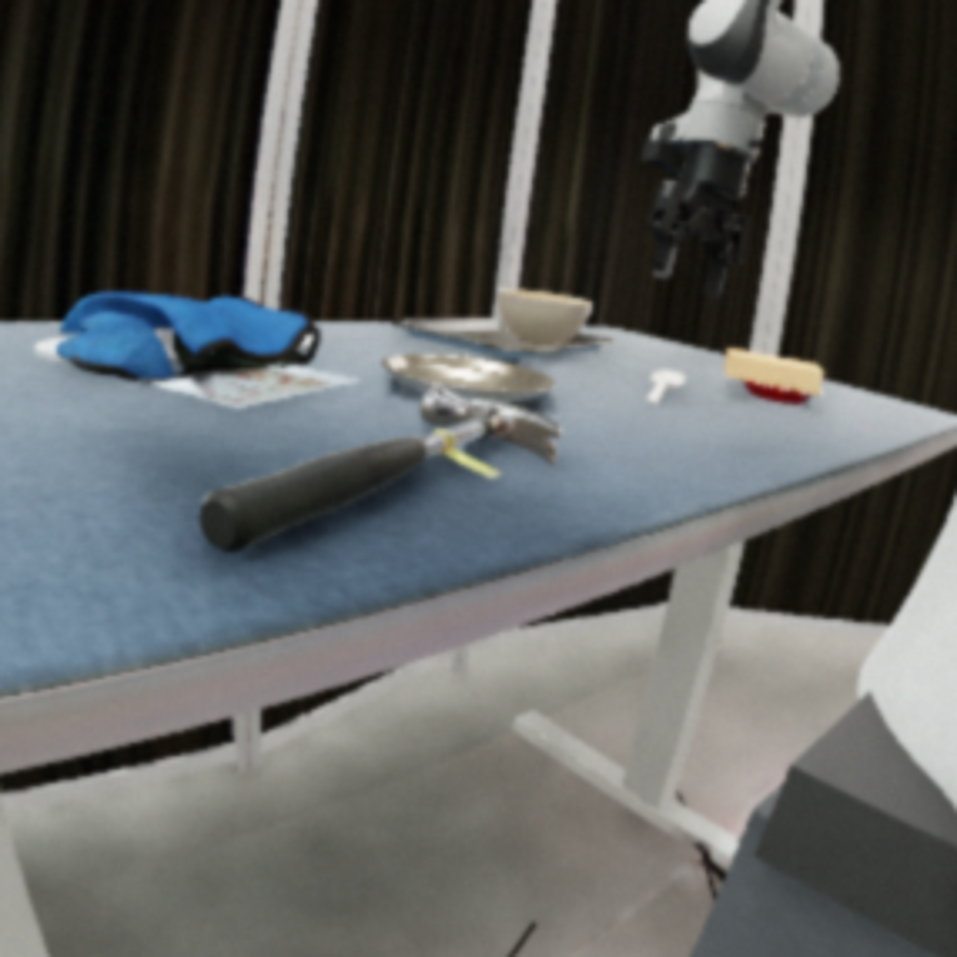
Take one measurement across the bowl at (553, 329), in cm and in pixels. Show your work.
True size ~ 10.3 cm
Edges: (499, 313), (584, 323)
Size in the image = sqrt((584 - 499)**2 + (323 - 313)**2) = 86 px
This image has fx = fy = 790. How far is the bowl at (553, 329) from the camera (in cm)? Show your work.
Distance from the camera = focal length * true size / size in the image = 790 * 10.3 / 86 = 94.6 cm
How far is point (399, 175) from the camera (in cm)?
112.1
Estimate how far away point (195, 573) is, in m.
0.26
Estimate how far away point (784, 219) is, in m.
1.63
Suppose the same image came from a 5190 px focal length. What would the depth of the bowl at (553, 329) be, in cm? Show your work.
Distance from the camera = focal length * true size / size in the image = 5190 * 10.3 / 86 = 621.6 cm
